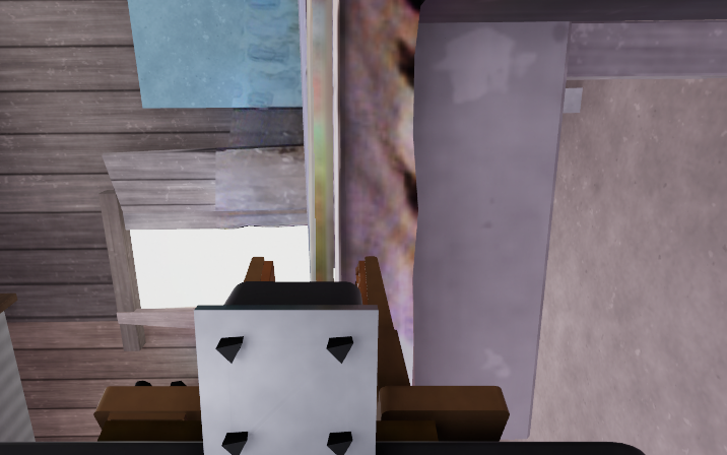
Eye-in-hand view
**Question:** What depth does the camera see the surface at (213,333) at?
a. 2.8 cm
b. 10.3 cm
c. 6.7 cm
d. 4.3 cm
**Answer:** c.

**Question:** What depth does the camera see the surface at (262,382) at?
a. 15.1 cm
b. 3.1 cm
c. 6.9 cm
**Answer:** c.

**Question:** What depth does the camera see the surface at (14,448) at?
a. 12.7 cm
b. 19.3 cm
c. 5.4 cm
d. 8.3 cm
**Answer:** d.

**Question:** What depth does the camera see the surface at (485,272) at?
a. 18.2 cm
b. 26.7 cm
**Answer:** b.

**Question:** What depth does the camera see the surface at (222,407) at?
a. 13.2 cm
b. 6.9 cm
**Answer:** b.

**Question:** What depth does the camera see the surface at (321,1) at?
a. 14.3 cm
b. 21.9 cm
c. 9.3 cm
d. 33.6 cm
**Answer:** a.

